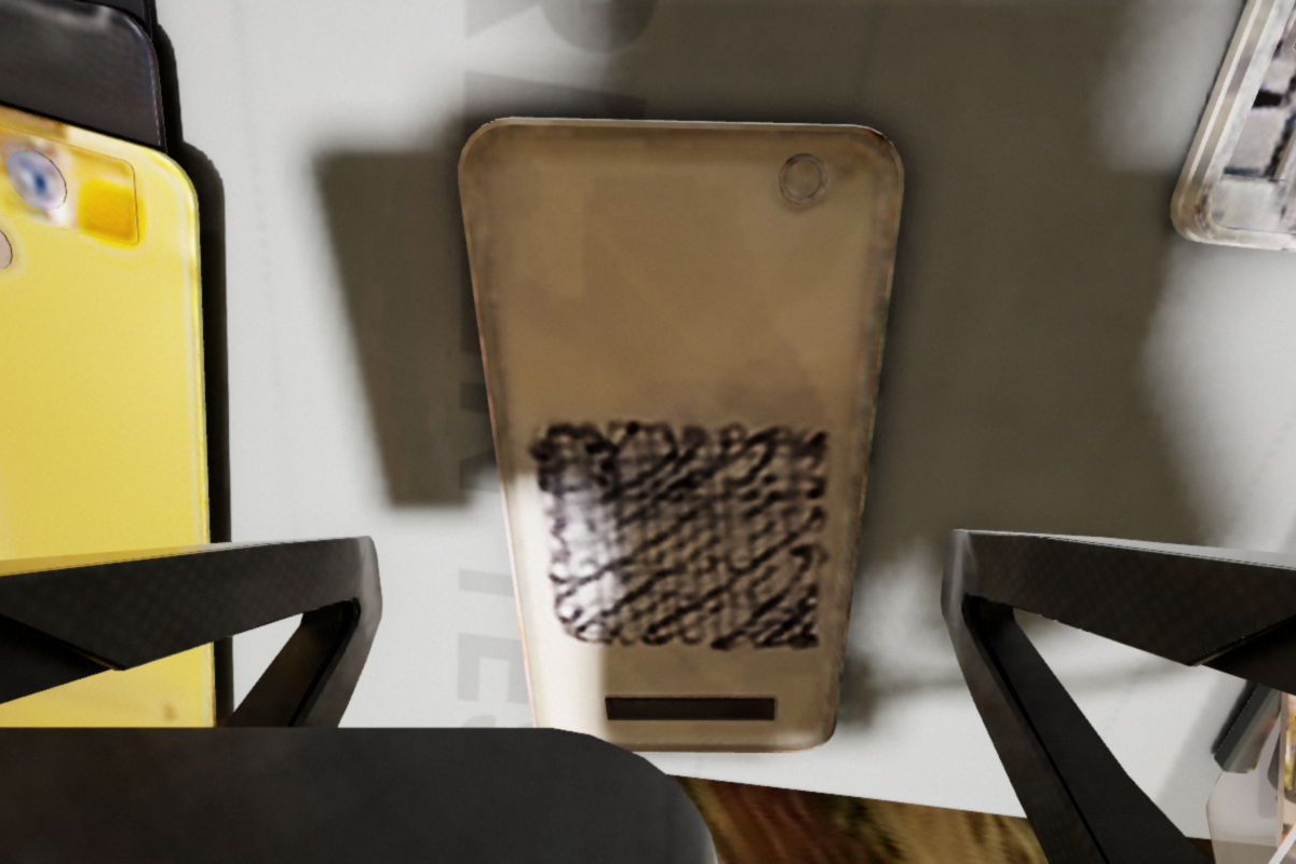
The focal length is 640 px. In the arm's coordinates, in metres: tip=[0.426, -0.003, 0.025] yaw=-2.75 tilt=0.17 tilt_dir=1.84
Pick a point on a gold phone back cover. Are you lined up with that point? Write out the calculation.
Gold phone back cover: at (613, 392)
Where the gripper would land: (670, 495)
Gap right in the picture ≈ -0.011 m
Gap up in the picture ≈ 0.022 m
Picture right, in the arm's axes = (cos(yaw), sin(yaw)) = (cos(-2.75), sin(-2.75)) = (-0.924, -0.382)
Picture up, in the arm's axes = (-sin(yaw), cos(yaw)) = (0.382, -0.924)
Move = gap right × picture right + gap up × picture up = -0.011 × (-0.924, -0.382) + 0.022 × (0.382, -0.924) = (0.019, -0.016) m
New position = tip + move = (0.426, -0.003) + (0.019, -0.016) = (0.445, -0.019) m
Distance to move = √(0.019² + (-0.016)²) = 0.025 m
Lined up (within 0.02 m)? 0.025 ≥ 0.02, so no
